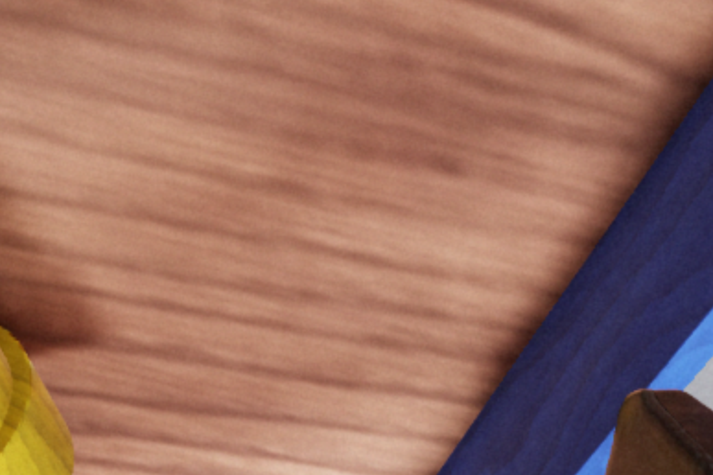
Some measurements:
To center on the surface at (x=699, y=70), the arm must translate right.
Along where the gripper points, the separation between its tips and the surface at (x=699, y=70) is 6 cm.
